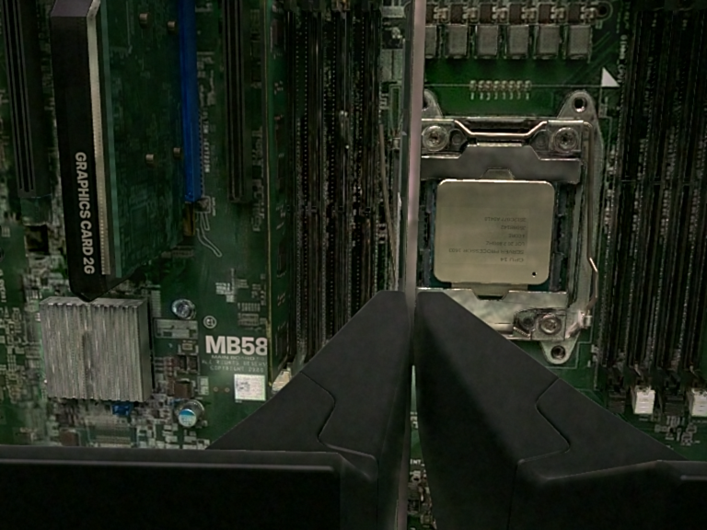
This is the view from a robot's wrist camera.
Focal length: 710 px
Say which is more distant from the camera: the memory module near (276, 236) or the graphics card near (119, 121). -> The memory module.
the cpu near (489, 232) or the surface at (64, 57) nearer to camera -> The surface at (64, 57).
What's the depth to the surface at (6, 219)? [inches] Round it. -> 11 in.
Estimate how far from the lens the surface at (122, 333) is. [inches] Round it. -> 11 in.
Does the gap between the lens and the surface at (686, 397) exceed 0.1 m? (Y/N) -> Y.
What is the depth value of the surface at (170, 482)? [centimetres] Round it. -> 4 cm.
